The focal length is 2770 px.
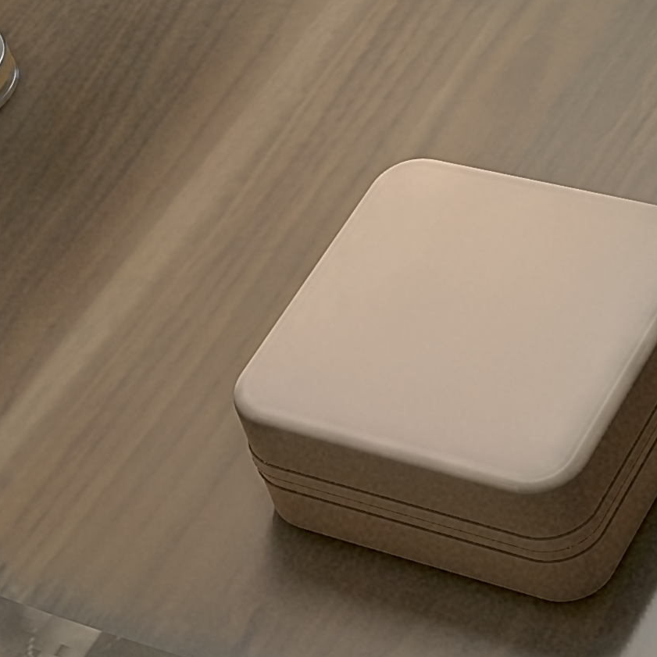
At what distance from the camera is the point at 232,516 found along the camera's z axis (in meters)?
0.744

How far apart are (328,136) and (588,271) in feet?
0.505

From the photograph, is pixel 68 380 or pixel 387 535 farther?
pixel 68 380

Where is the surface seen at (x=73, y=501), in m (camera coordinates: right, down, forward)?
(-0.070, 0.048, 0.762)

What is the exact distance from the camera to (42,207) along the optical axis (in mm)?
851

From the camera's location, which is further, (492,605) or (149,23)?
(149,23)

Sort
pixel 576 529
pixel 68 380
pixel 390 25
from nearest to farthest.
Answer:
pixel 576 529 → pixel 68 380 → pixel 390 25

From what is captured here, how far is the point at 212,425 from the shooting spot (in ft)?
2.525

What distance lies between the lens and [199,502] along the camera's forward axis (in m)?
0.751

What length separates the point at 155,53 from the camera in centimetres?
88.9

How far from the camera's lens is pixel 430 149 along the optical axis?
2.709 ft

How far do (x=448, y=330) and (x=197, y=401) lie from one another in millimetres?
99

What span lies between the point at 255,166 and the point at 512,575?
194 millimetres

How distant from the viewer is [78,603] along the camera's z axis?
0.737 meters

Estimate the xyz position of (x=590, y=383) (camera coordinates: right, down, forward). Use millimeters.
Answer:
(65, 13, 683)

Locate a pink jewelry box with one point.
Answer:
(420, 373)

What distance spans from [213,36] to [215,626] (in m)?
0.240

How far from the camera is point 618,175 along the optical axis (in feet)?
2.620
